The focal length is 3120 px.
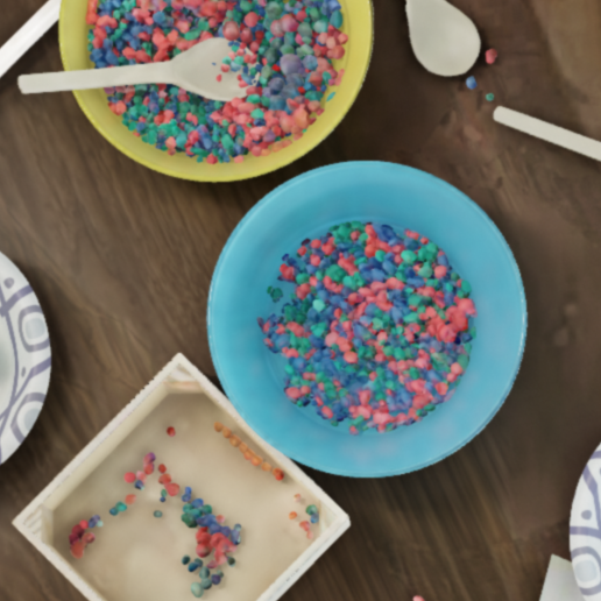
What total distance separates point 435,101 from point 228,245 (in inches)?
6.42

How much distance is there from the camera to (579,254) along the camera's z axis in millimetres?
1778

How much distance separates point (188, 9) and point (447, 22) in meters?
0.150

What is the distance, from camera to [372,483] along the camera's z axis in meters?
1.763

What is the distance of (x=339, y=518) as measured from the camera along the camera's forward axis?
66.89 inches

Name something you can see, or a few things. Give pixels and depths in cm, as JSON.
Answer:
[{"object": "blue bowl", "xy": [382, 198], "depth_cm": 174.7}, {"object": "cream spoon", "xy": [453, 42], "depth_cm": 179.3}, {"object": "wooden box", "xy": [158, 584], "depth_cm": 175.4}]

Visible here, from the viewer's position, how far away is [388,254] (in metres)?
1.763

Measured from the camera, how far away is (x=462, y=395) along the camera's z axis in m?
1.745

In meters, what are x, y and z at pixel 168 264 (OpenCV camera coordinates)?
(-0.076, -0.020, 1.784)

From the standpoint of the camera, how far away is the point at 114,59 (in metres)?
1.757

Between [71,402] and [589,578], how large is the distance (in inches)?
12.21

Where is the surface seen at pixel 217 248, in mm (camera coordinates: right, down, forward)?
(-48, -30, 1784)

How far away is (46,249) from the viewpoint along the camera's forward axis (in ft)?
5.862

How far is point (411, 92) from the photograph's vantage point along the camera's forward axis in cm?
179.4

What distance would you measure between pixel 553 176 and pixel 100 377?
0.283 meters
